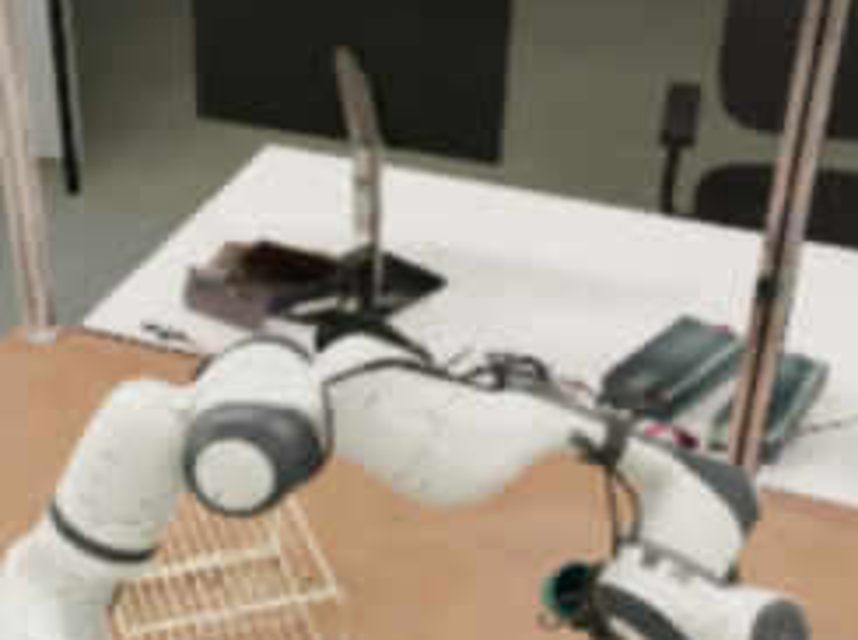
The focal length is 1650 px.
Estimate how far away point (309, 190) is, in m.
3.15
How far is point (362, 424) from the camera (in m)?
1.41
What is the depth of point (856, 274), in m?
2.82
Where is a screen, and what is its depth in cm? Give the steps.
Position in the image: (362, 54)
Edge pixels: (196, 112), (503, 147)
Size in pixels = √((503 - 196)² + (147 - 112)²) = 309 px
Real size ≈ 52.0 cm
Depth = focal length · real size / size in pixels = 1650 · 52.0 / 309 = 277.7 cm
